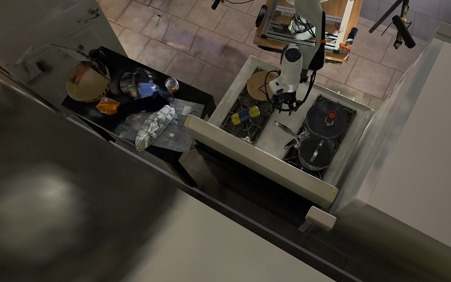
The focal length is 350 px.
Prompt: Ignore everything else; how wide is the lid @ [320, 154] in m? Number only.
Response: 0.17

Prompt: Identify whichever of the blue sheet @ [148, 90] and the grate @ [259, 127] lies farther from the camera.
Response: blue sheet

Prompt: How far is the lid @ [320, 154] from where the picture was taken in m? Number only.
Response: 1.67

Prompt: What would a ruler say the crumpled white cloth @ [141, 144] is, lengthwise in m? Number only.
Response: 0.32

